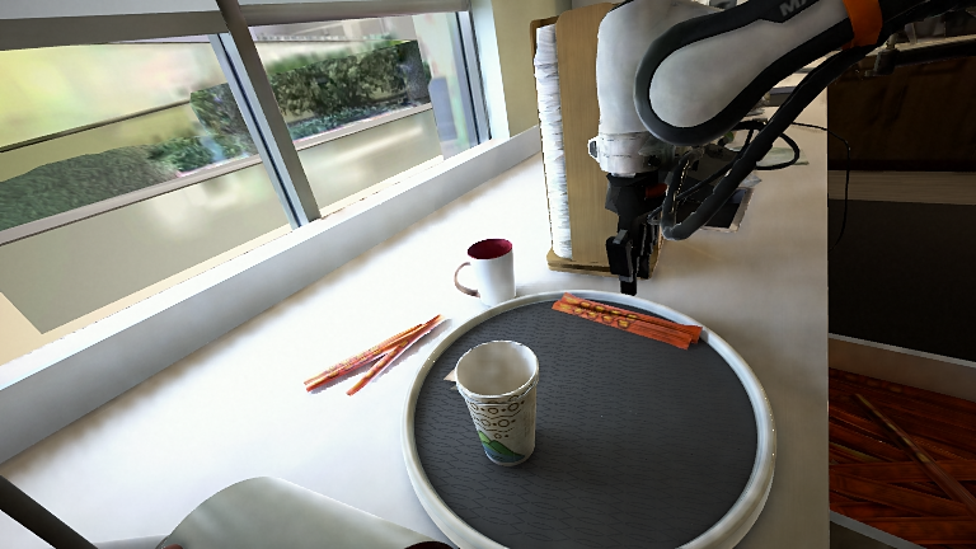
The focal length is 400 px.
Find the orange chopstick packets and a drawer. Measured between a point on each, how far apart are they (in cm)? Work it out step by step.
Orange chopstick packets: pixel (604, 318), depth ≈ 64.3 cm
Drawer: pixel (928, 374), depth ≈ 59.9 cm
Gap in the image plane ≈ 48.0 cm
Depth gap = 64.3 - 59.9 = 4.4 cm
Total distance = √(gap in the image plane² + depth gap²) = √(48.0² + 4.4²) = 48.2 cm
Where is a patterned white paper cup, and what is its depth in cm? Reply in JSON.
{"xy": [516, 426], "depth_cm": 41.1}
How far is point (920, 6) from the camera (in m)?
0.274
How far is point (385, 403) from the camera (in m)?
0.601
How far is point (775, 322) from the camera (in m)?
0.613
